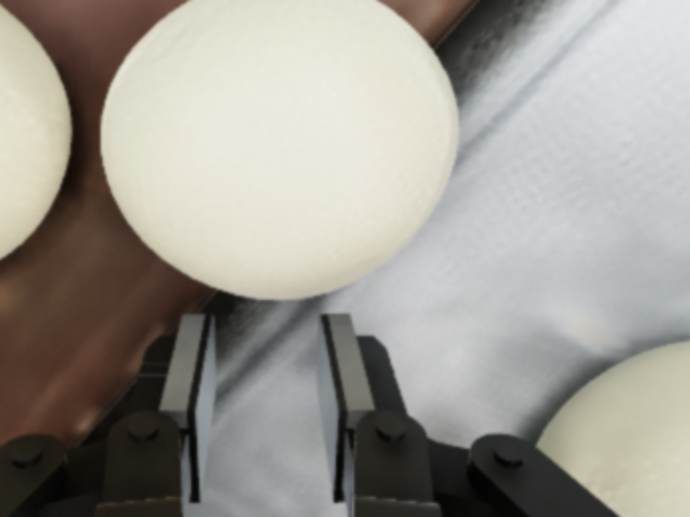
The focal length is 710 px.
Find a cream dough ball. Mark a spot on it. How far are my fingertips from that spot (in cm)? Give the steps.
Where the fingertips would meet: pixel (266, 364), depth ≈ 15.9 cm
Cream dough ball: pixel (226, 167), depth ≈ 11.7 cm
Forward = object depth - fingertip depth = 11.7 - 15.9 = -4.2 cm
Right of the fingertips ≈ -0.7 cm
Down from the fingertips ≈ -3.9 cm
Distance = √(forward² + right² + down²) = √((-4.2)² + (-0.7)² + (-3.9)²) = 5.8 cm
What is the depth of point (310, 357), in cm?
17.4
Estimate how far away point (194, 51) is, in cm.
11.8
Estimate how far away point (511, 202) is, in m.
0.16
